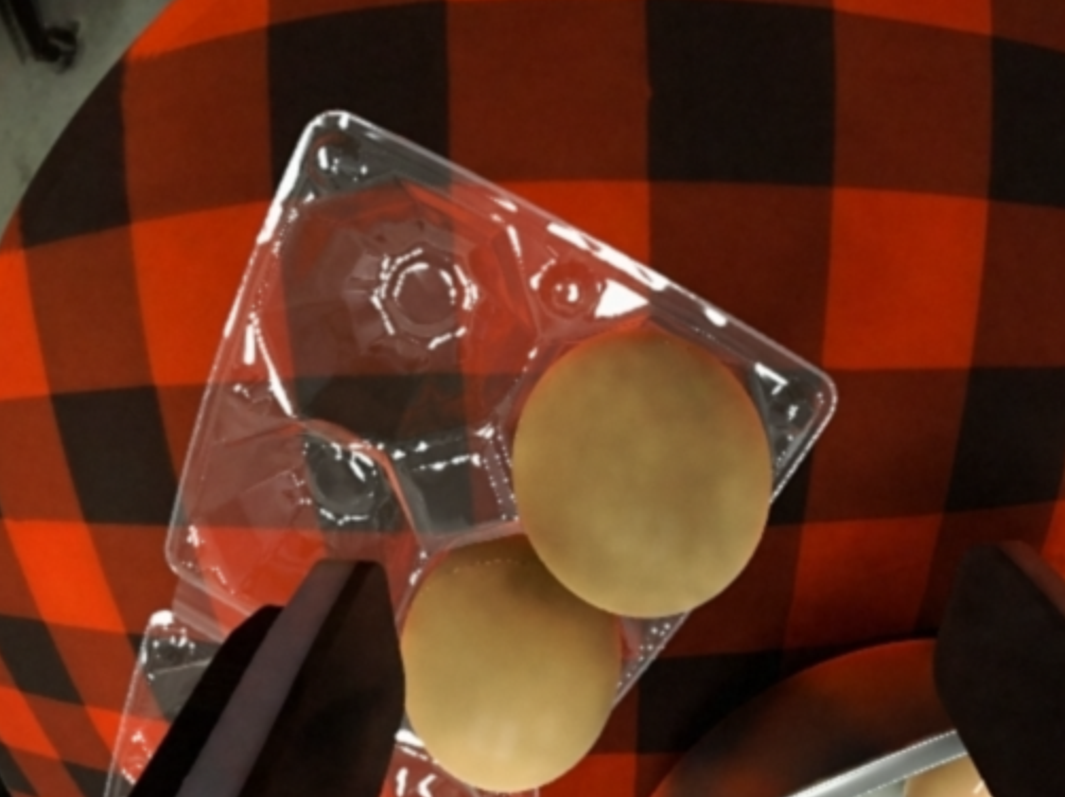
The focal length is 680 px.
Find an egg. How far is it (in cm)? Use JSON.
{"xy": [646, 471], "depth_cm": 8.7}
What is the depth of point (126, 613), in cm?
17.2
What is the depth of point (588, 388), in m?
0.10
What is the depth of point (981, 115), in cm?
12.7
